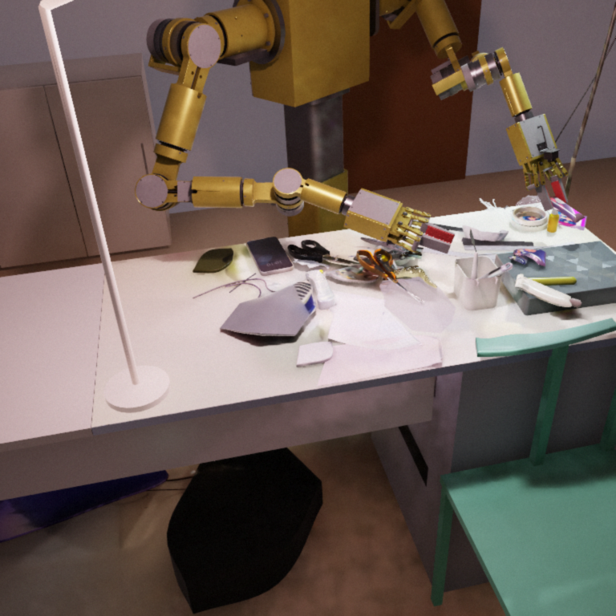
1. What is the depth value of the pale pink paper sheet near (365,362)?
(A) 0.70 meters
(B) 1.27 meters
B
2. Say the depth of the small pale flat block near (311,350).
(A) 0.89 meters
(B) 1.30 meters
B
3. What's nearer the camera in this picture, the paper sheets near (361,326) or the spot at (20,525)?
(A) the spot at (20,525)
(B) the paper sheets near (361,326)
B
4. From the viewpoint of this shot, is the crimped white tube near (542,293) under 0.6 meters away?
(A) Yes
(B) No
B
